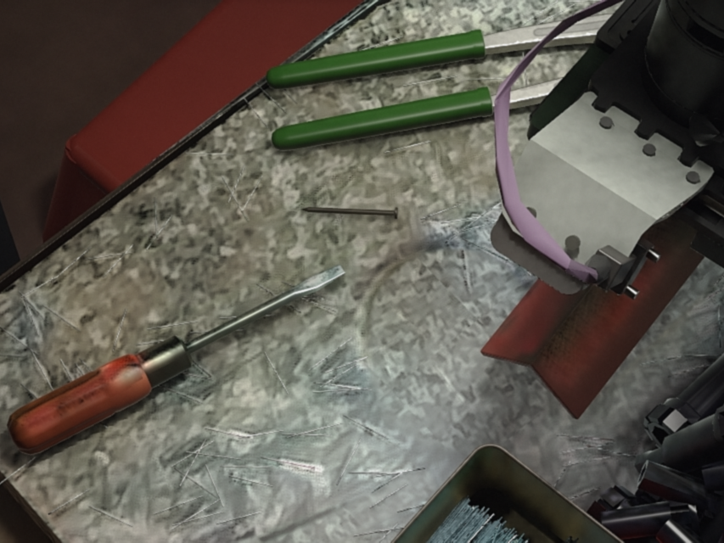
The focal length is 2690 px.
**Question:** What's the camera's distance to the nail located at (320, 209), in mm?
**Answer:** 1188 millimeters.

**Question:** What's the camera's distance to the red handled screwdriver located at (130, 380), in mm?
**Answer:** 1138 millimeters.

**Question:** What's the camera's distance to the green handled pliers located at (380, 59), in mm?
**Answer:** 1211 millimeters.

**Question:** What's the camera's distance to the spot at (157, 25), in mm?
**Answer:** 2102 millimeters.

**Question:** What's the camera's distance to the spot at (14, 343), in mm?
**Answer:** 1169 millimeters.

